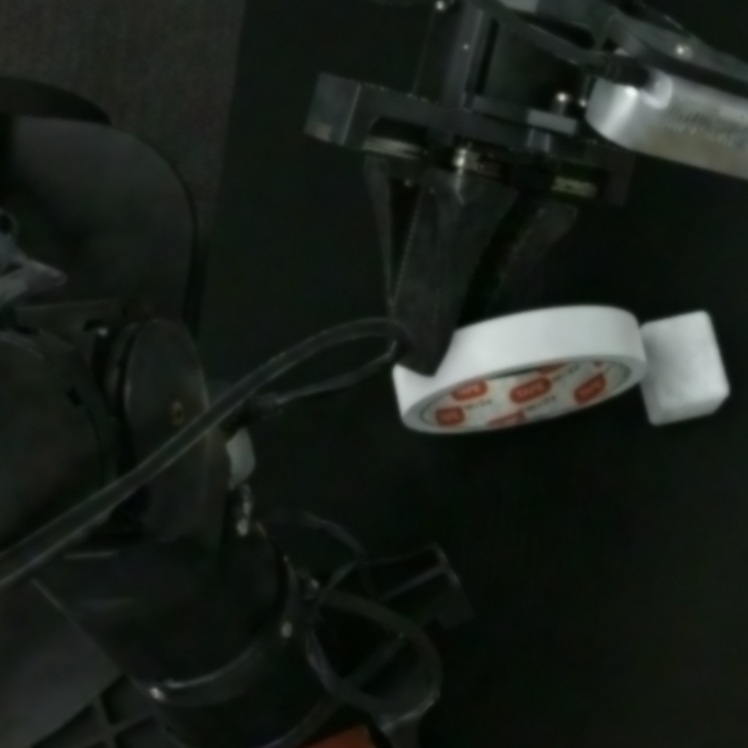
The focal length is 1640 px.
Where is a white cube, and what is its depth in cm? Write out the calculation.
Location: (686, 371)
Opposite edges: (667, 318), (692, 416)
Apparent size = sqrt((692 - 667)^2 + (416 - 318)^2) = 101 px
Physical size: about 4.1 cm
Distance = focal length * physical size / apparent size = 1640 * 4.1 / 101 = 66.6 cm
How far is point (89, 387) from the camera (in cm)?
36.8
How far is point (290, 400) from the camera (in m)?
0.54
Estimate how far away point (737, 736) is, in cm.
62.3
